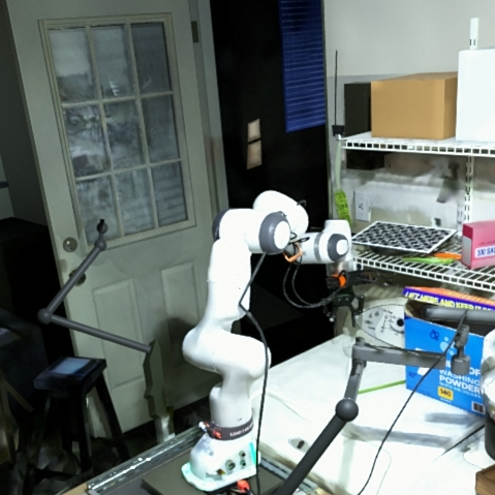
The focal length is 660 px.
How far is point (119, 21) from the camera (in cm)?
273.1
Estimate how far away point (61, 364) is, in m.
2.89
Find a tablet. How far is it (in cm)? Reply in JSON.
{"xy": [74, 369], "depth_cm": 282.8}
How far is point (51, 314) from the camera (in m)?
1.88
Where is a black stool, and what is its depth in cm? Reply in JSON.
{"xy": [81, 389], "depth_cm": 272.0}
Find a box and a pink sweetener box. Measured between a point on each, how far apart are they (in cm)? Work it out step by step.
Box: pixel (414, 104), depth ≈ 192.8 cm
Pink sweetener box: pixel (478, 235), depth ≈ 196.7 cm
Gap across the image ≈ 42.5 cm
Depth gap = 196.7 - 192.8 = 3.9 cm
Straight-line distance = √(gap across the image² + depth gap²) = √(42.5² + 3.9²) = 42.7 cm
